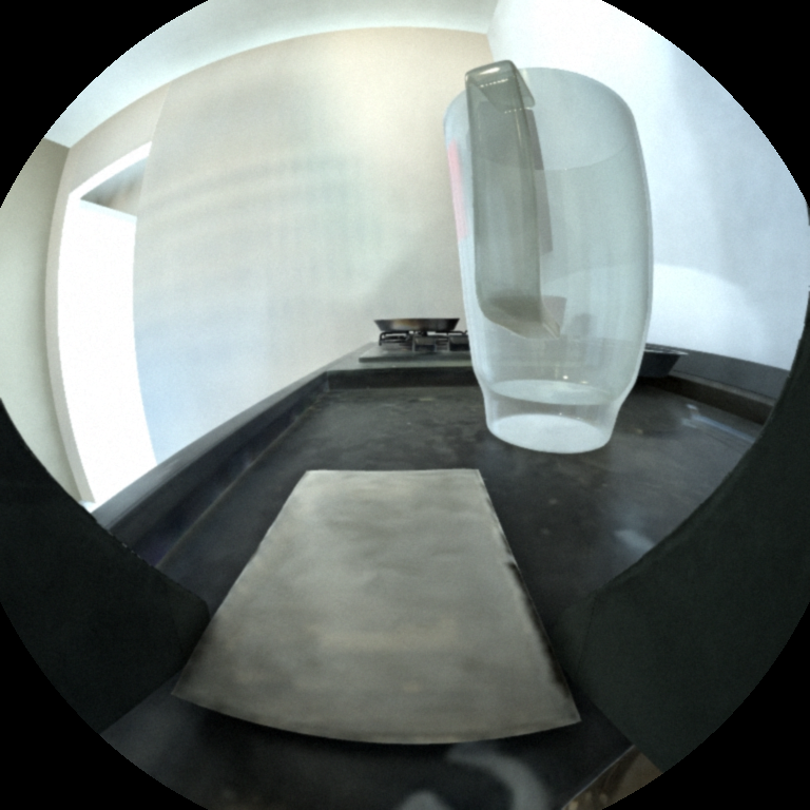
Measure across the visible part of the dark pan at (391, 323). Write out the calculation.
True size ≈ 17.3 cm
Edge pixels: (376, 324), (456, 324)
Apparent size = 456 − 376 = 80 px
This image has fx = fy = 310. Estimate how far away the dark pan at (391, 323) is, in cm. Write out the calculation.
Depth = focal length × true size ÷ apparent size = 310 × 17.3 ÷ 80 = 67.0 cm
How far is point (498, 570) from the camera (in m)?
0.072
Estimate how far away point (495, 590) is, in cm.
6.4
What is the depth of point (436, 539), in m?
0.086
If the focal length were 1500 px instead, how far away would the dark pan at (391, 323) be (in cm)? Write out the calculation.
Depth = focal length × true size ÷ apparent size = 1500 × 17.3 ÷ 80 = 324.4 cm
